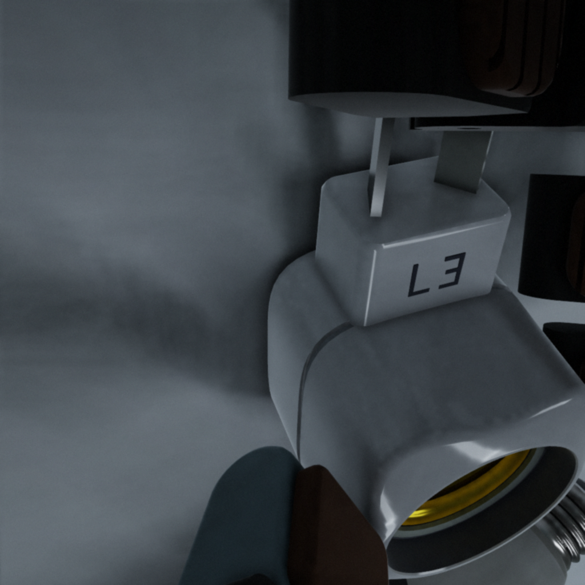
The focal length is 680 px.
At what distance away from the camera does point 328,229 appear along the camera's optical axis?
0.099 metres

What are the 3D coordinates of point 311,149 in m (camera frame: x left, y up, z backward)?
(-0.003, 0.021, -0.099)

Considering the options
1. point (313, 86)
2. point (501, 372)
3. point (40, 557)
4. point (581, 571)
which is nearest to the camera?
point (313, 86)

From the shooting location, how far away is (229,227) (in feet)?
0.339

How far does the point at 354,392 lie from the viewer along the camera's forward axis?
3.66 inches

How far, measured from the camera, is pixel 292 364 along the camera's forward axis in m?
0.107

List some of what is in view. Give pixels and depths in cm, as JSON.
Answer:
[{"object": "white bulb socket", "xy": [403, 372], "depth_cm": 9.2}]

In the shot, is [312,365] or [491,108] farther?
[312,365]

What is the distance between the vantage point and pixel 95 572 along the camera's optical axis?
0.157 metres

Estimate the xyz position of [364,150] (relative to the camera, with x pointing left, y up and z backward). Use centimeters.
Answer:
(-1.1, 2.2, -10.3)

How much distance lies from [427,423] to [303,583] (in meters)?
0.027

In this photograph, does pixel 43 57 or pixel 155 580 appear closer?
pixel 43 57

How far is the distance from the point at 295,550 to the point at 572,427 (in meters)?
0.044

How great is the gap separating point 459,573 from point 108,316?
0.438 ft

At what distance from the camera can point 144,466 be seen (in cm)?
13.6

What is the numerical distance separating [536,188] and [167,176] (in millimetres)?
57

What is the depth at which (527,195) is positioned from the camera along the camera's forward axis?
0.124m

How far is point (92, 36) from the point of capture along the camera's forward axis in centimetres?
7.7
